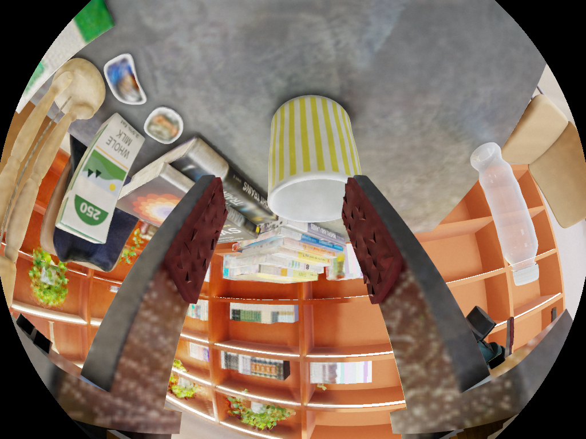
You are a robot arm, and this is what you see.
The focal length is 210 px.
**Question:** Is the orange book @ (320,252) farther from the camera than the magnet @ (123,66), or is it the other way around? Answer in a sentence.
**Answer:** The orange book is further.

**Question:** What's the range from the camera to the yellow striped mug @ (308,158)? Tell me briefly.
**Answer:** Roughly 13.2 centimetres from the viewpoint.

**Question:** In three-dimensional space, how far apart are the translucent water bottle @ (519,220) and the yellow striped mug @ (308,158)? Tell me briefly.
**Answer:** 26.4 centimetres or so.

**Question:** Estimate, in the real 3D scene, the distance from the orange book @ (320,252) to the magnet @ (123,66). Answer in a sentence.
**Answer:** It's about 50.5 centimetres.

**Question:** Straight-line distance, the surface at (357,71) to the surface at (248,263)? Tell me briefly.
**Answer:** Best guess: 41.3 centimetres.

